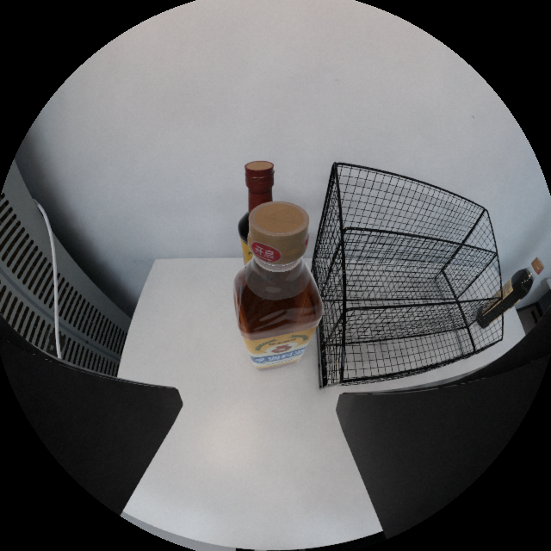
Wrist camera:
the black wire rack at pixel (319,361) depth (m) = 0.30
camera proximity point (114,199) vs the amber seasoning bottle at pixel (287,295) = amber seasoning bottle at pixel (287,295)
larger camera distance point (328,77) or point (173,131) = point (173,131)
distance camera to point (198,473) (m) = 0.17
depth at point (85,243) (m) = 0.37
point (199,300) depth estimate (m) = 0.37
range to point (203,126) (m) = 0.21
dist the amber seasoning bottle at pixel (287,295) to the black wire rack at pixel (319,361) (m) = 0.22
